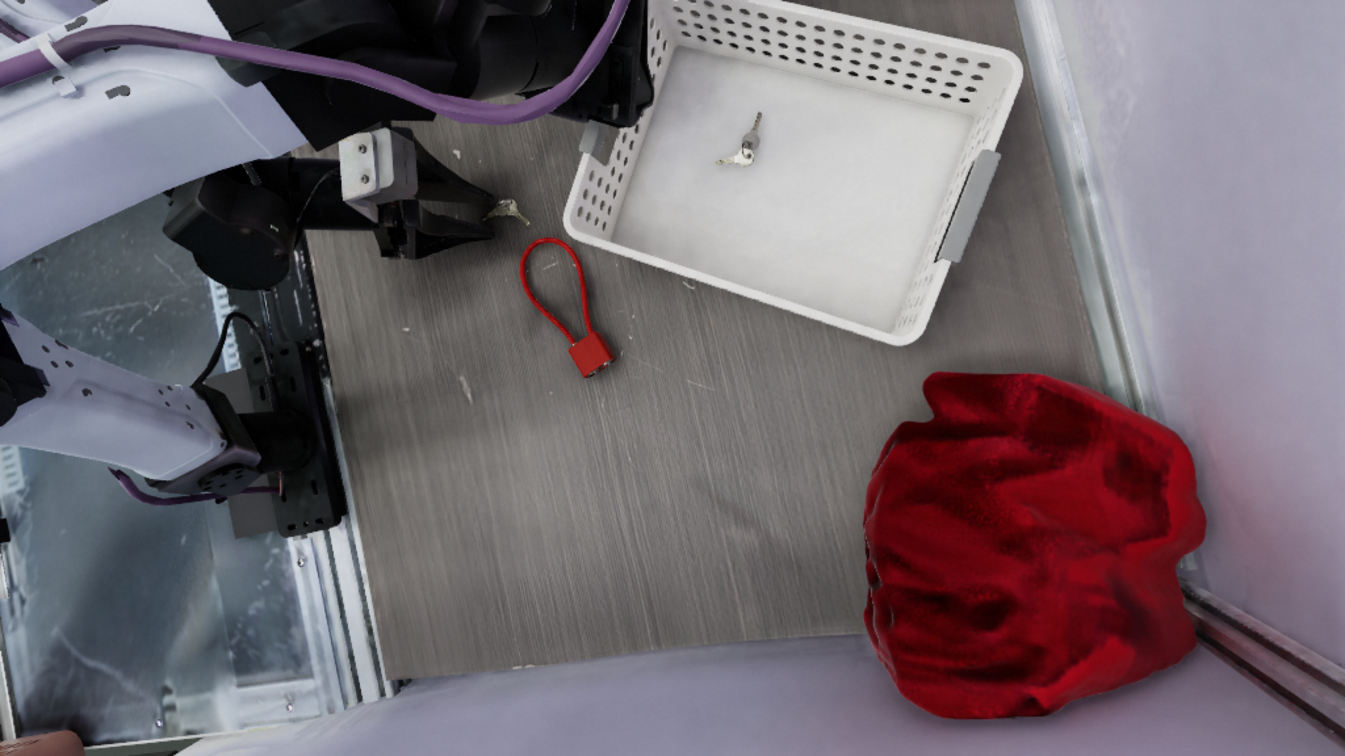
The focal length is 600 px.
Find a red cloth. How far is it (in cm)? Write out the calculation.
Location: (988, 495)
Edge pixels: (1035, 374), (1035, 716)
Size in pixels = 716 − 374 = 342 px
Real size ≈ 22.0 cm
Distance = focal length × real size ÷ size in pixels = 600 × 22.0 ÷ 342 = 38.6 cm
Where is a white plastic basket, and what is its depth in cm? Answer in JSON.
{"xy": [829, 234], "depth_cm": 51.6}
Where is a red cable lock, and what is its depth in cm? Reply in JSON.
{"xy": [590, 352], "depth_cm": 54.9}
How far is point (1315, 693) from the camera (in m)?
0.33
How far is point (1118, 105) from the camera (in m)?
0.44
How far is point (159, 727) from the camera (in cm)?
69.5
